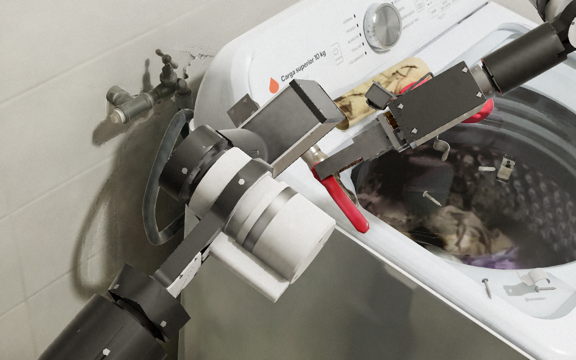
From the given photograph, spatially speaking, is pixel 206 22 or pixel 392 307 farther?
pixel 206 22

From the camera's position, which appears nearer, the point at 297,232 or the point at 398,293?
the point at 297,232

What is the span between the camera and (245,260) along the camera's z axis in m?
0.631

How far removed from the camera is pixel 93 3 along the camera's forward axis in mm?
1298

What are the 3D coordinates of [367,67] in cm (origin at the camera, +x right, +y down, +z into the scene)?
(11.9, -16.8, 139.6)

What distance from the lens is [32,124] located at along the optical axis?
132.3 cm

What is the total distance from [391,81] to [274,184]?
744 mm

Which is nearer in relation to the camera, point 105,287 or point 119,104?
point 119,104

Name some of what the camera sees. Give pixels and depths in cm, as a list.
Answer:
- grey water tap (123, 101): 139.4 cm
- grey hose (160, 238): 143.7 cm
- metal pipe clamp (437, 143): 130.0 cm
- silver clamp (501, 176): 127.1 cm

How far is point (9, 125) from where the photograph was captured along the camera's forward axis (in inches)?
50.78

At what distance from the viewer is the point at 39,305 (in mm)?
1548

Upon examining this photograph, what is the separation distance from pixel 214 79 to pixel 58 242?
43.9 cm

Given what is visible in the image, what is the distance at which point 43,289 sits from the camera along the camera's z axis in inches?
60.37

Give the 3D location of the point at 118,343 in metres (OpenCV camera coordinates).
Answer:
(-0.105, 0.101, 0.579)

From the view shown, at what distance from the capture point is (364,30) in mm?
1385

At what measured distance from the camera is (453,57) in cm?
147.7

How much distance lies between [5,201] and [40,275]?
0.195 meters

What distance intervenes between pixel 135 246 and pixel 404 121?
35.51 inches
